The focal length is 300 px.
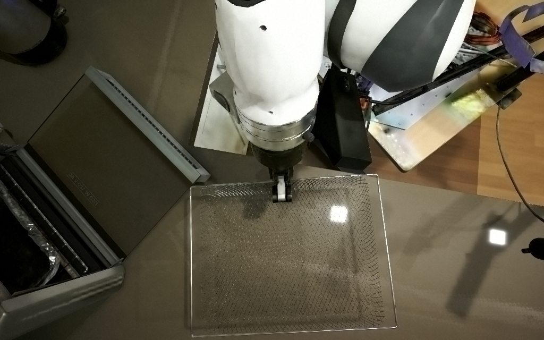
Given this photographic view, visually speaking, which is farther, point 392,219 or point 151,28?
point 151,28

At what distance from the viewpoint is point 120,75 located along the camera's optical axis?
2.306 ft

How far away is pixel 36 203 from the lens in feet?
1.965

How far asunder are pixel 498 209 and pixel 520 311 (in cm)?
19.1

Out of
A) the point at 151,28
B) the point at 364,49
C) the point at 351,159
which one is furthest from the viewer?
the point at 151,28

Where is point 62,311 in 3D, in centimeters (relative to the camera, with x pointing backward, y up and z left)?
(-43.0, -20.2, 29.8)

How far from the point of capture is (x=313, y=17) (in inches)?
8.38

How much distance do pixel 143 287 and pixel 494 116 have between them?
5.938 feet

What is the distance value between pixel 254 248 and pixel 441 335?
1.278 feet

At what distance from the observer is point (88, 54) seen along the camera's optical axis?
2.352 feet

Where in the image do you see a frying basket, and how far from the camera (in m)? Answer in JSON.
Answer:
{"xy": [190, 292], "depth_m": 0.474}

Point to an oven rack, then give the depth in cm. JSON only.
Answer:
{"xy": [86, 269], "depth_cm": 52.1}

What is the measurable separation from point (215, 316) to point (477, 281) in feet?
1.681

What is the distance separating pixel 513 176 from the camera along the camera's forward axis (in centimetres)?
152.1

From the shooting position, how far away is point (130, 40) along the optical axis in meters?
0.720

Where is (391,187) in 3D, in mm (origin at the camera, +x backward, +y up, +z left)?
(-626, -37, -249)

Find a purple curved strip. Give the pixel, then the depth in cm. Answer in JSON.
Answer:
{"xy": [521, 51], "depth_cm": 62.6}

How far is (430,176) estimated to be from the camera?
1538mm

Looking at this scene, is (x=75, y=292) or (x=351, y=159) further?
(x=75, y=292)

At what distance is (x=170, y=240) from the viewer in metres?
0.622
